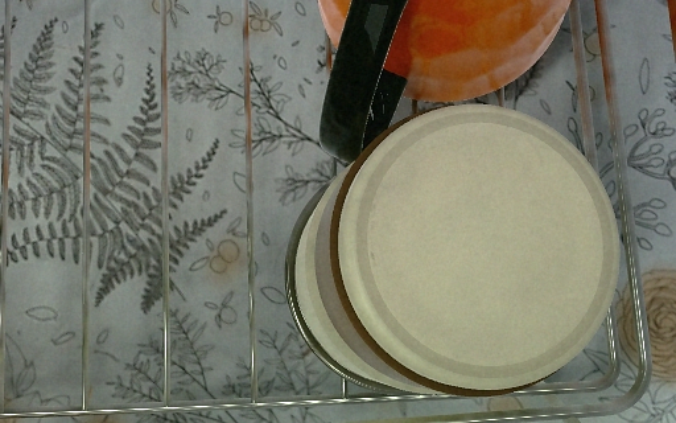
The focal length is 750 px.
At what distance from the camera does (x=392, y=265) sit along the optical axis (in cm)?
16.4

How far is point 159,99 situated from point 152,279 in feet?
0.24

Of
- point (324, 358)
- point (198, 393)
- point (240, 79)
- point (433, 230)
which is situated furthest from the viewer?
point (240, 79)

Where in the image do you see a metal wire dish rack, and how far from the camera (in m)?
(634, 265), 0.220 m

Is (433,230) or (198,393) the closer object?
(433,230)

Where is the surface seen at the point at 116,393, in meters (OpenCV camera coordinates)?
(-0.083, 0.068, 0.282)

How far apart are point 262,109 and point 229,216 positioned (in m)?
0.04

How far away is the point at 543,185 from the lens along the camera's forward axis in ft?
0.57

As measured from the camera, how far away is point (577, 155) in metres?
0.17

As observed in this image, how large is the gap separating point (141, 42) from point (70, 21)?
0.107ft

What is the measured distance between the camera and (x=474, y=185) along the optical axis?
170mm

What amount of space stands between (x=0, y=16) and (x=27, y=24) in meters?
0.01

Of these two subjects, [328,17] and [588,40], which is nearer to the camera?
[328,17]

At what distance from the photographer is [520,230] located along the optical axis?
17.0 cm

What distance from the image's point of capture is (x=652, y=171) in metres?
0.28

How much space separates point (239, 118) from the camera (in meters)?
0.30

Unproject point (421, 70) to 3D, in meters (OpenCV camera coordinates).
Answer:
(0.026, -0.043, 0.233)

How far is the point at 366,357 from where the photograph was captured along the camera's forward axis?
186 mm
